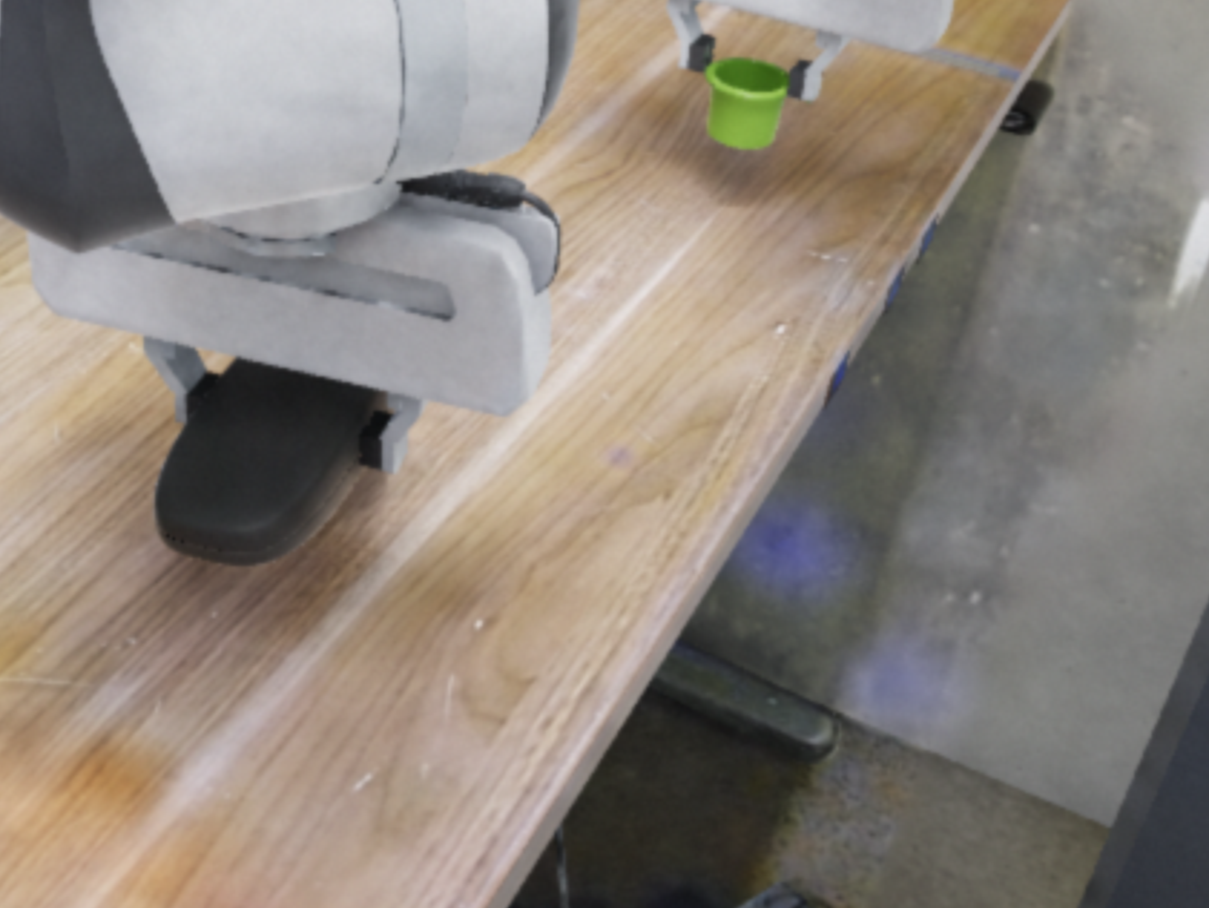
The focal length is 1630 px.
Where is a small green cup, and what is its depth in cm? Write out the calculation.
Pixel: (742, 113)
Edge pixels: (709, 103), (783, 103)
Size in pixels = 783 - 709 = 74 px
Actual size ≈ 4.1 cm
Distance = focal length × actual size / size in pixels = 1630 × 4.1 / 74 = 90.3 cm
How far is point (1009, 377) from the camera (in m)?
1.52
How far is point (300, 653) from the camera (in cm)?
63.9
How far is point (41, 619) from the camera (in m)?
0.64
